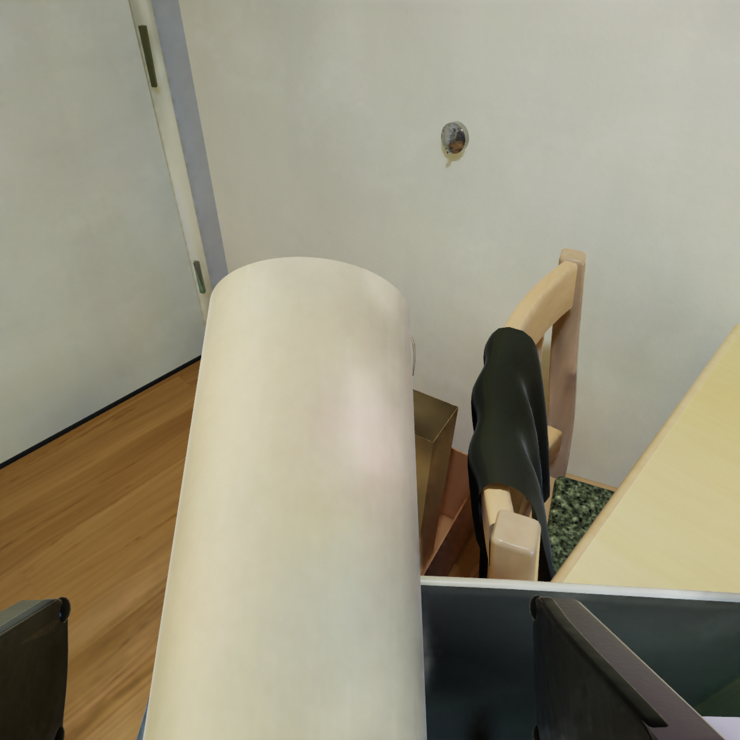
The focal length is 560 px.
How far away from the viewer does pixel (x=188, y=170) sit? No need to be exact. Write numbers in words. One hundred fifty-four centimetres
How far away from the viewer does the cardboard tube at (x=328, y=546) sit? No need to be exact. Write numbers in words. Nine centimetres
How far away from the viewer does pixel (x=240, y=176) sit? No need to be exact. Write numbers in words. One hundred fifty centimetres
How far away from the viewer does pixel (x=329, y=231) sit? No need to be exact. Write numbers in words. One hundred thirty-five centimetres
How far away from the viewer does pixel (x=29, y=613) sit? No need to be exact. Write numbers in words. Seven centimetres
How far away from the viewer does pixel (x=147, y=173) sit? No need to be exact. Write numbers in words. One hundred forty-five centimetres
Measure the straight-line distance from pixel (x=147, y=173) to the cardboard tube at (x=328, y=546). No need to be exact. Write numbers in words. One hundred fifty-seven centimetres
